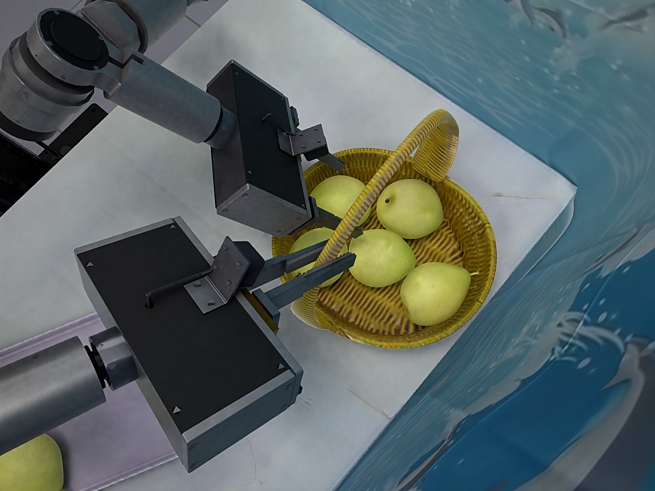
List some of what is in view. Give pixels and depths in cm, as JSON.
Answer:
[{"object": "pale yellow pear", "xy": [412, 207], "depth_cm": 56.5}]

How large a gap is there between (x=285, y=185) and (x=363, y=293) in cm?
24.7

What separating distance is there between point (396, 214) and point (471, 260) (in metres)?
0.122

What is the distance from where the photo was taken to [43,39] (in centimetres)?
30.6

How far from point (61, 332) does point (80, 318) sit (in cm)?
3.9

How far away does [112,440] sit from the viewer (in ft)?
1.964

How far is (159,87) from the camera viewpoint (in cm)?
35.7

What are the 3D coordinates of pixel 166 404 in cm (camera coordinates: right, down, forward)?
(-8.7, 8.6, 25.1)

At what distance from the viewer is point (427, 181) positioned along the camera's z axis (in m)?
0.603

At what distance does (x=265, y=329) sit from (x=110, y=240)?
130mm

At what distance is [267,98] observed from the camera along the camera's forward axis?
0.472 metres

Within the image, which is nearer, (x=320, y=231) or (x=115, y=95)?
(x=115, y=95)

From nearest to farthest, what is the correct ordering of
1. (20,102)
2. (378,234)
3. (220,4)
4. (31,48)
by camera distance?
(31,48)
(20,102)
(378,234)
(220,4)

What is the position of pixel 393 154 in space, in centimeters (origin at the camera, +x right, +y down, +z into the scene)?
(5.3, -7.3, 37.4)

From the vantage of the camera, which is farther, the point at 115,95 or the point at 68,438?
the point at 68,438

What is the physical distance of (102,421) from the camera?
1.987 ft

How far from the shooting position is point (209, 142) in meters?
0.412

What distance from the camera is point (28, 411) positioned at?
0.243 metres
